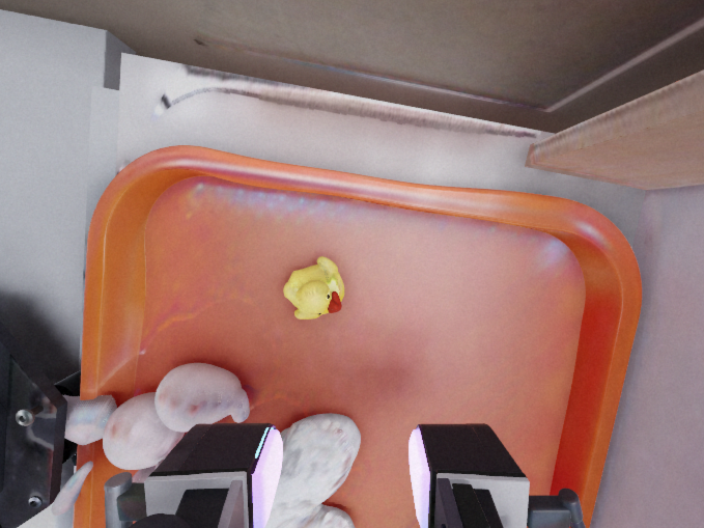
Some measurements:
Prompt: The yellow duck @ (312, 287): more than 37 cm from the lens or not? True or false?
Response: false

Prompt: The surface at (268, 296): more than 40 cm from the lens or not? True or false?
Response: false

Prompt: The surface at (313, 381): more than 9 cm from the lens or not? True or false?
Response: true

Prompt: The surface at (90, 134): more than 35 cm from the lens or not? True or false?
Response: false

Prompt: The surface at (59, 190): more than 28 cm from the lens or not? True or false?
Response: false

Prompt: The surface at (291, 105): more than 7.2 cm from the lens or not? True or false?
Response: true

